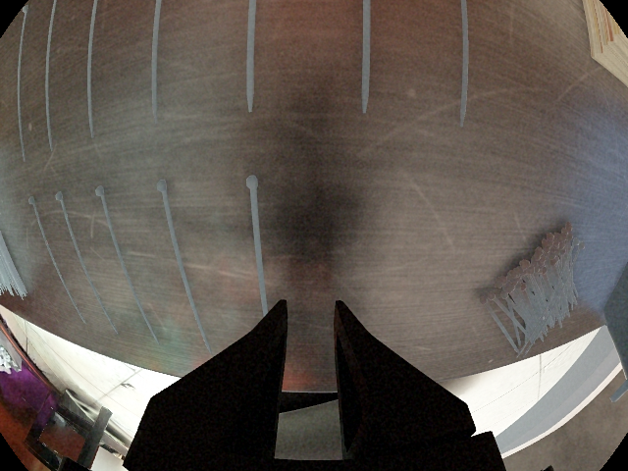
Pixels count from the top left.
Tell me how far into the scene the spot at <158, 6> sits, measured from the camera.
60 mm
Which has the larger depth value, the spot at <316, 456> or the spot at <244, 352>?
the spot at <316, 456>
Give the depth of the spot at <547, 314> relative to the camera.
133 mm
